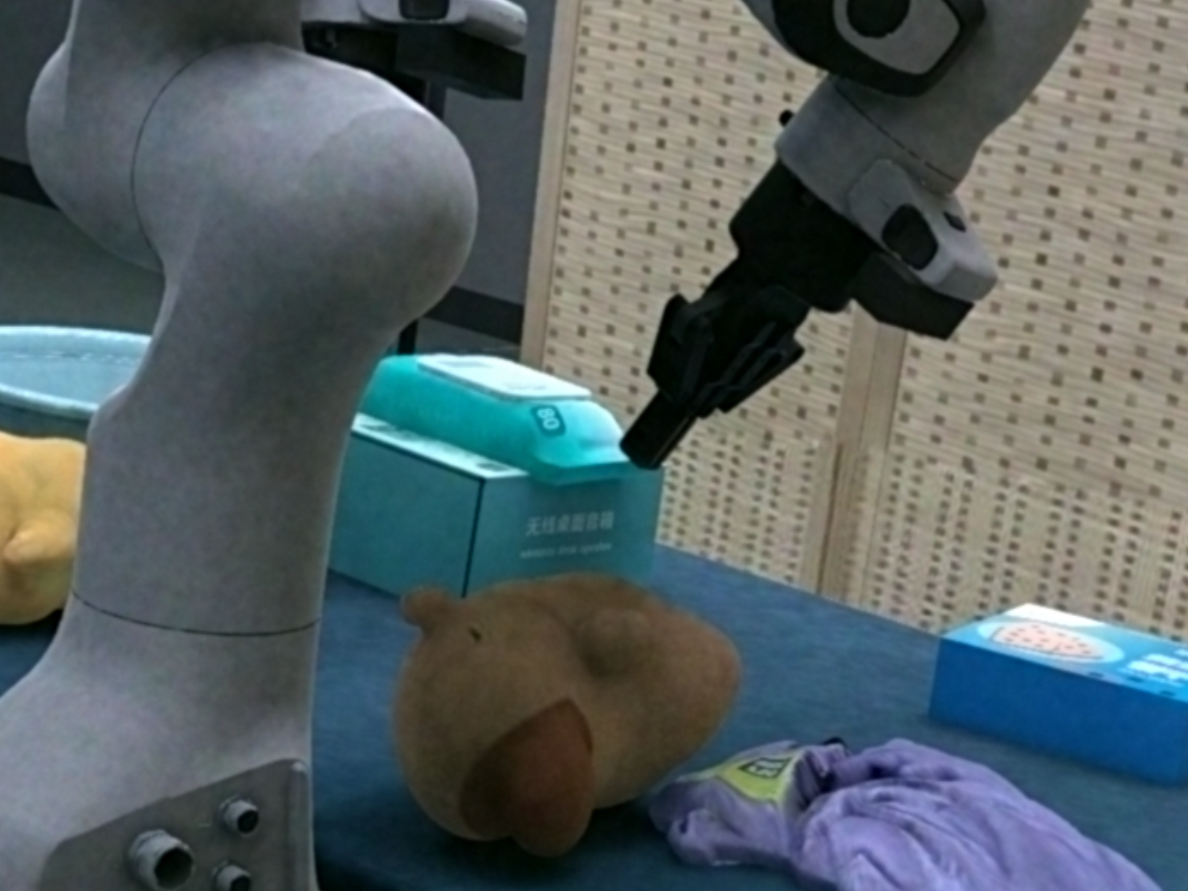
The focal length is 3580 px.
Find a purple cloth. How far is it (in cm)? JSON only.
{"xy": [966, 838], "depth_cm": 181.8}
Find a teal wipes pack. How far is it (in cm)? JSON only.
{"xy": [546, 435], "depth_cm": 221.6}
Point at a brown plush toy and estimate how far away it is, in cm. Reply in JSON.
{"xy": [585, 676], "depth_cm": 179.0}
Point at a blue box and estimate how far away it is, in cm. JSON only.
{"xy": [1024, 662], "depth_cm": 212.7}
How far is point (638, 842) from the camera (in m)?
1.838
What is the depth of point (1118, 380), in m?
2.871
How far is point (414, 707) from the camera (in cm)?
175.3
